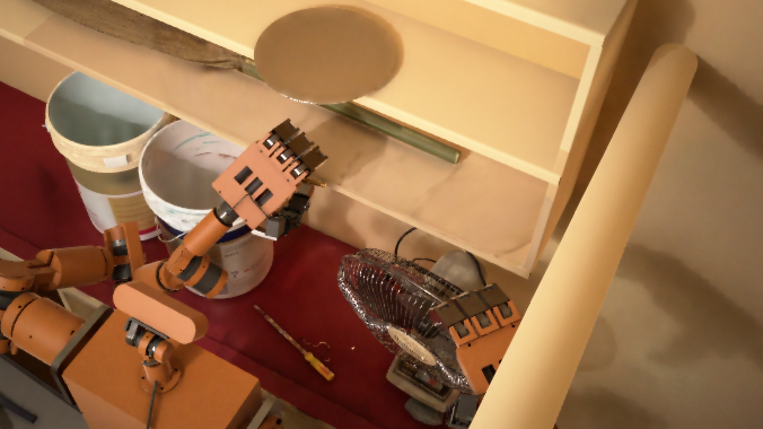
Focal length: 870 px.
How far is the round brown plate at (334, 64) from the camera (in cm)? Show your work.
Real span ~ 25.4 cm
Edge pixels: (254, 55), (394, 55)
Span in pixels = 394 - 254 = 140 px
Depth = focal length * real span / span in pixels = 870 * 25.4 / 140 = 157.8 cm
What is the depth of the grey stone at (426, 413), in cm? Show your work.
Real span ~ 9.4 cm
Edge pixels: (405, 403), (442, 422)
Span in pixels = sqrt((442 - 405)**2 + (422 - 403)**2) = 42 px
Depth = focal length * real span / span in pixels = 870 * 9.4 / 42 = 194.7 cm
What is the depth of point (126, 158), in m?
2.074
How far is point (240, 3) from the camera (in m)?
1.680
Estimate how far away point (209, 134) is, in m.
2.150
